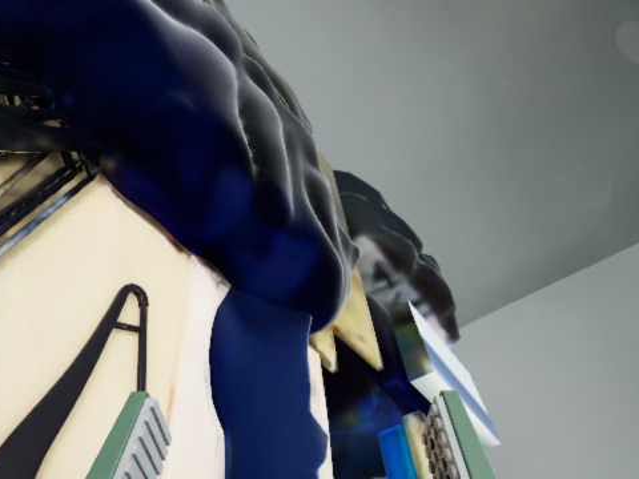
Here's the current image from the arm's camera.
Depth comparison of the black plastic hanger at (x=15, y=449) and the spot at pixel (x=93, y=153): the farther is the spot at pixel (x=93, y=153).
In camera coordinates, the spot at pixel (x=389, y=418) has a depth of 125.7 centimetres.
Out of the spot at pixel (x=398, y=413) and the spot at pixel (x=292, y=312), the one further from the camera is the spot at pixel (x=398, y=413).
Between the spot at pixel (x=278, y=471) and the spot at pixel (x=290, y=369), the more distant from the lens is the spot at pixel (x=290, y=369).
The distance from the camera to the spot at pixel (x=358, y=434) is 123.1 centimetres.
